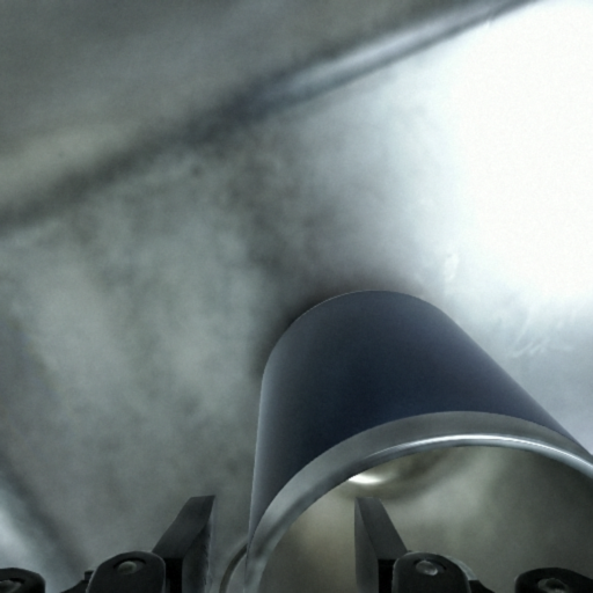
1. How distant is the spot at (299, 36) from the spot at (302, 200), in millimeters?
54 mm
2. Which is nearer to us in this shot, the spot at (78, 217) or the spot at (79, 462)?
the spot at (78, 217)
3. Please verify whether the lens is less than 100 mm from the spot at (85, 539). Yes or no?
no
